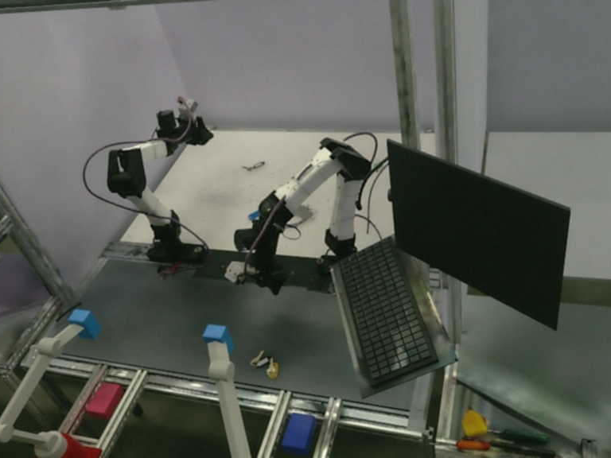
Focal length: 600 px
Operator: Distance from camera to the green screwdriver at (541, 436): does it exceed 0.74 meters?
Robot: Yes.
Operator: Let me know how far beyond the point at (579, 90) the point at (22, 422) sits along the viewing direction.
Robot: 0.51 meters.
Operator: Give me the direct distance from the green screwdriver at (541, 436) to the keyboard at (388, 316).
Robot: 0.49 meters.
